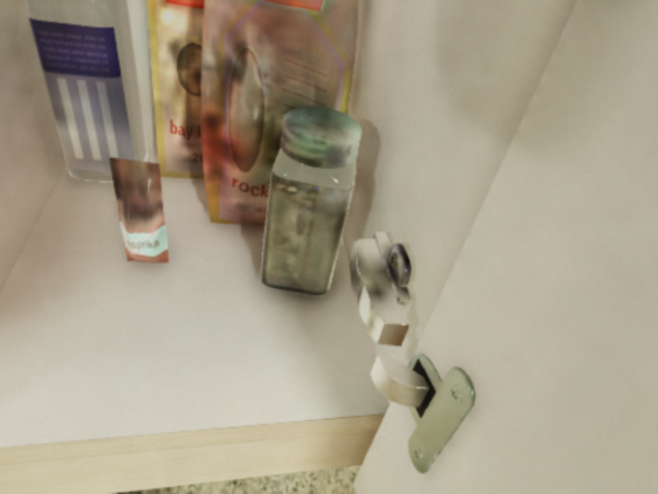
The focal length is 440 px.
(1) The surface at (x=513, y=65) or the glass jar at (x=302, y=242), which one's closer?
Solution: surface at (x=513, y=65)
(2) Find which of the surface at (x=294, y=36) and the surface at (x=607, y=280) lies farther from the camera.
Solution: surface at (x=294, y=36)
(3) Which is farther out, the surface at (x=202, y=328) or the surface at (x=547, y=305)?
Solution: surface at (x=202, y=328)
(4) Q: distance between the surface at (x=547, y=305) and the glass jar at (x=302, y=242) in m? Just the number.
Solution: 0.173
